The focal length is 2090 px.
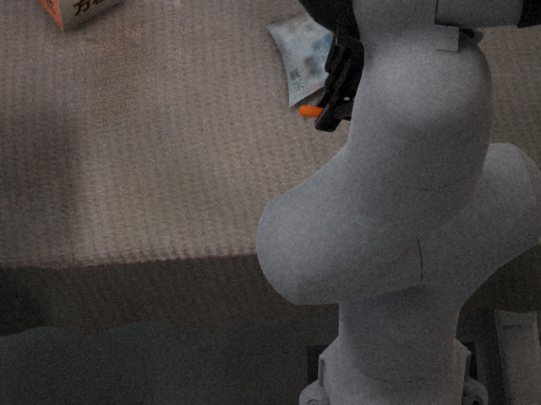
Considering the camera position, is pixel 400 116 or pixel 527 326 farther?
pixel 527 326

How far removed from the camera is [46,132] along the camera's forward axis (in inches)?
90.48

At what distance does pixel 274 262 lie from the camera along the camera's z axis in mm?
1765

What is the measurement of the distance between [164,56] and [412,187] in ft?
2.598

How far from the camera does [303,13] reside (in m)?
2.378

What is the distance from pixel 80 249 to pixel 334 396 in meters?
0.365

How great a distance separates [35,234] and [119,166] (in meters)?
0.122

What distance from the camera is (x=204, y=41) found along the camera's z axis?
92.90 inches

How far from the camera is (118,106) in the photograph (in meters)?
2.315

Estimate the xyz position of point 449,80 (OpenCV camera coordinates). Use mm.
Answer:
(131, -89, 1529)

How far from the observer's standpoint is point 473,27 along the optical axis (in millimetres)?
1549

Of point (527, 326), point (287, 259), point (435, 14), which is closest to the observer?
point (435, 14)

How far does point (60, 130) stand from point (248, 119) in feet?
0.679

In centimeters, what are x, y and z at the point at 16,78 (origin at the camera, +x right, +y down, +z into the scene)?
(-28.5, -14.0, 234.0)

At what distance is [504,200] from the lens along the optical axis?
1.767 m

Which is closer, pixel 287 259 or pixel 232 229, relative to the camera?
pixel 287 259

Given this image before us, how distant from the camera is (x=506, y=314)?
2932 mm

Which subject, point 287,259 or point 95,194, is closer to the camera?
point 287,259

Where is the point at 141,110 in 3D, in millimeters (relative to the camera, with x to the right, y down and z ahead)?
(-143, -102, 2311)

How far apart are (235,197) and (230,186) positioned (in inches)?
0.64

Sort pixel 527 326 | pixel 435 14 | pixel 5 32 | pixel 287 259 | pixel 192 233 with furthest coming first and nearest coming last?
pixel 527 326 → pixel 5 32 → pixel 192 233 → pixel 287 259 → pixel 435 14

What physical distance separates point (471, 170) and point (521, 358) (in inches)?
53.49

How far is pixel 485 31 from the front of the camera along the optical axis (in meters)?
2.357
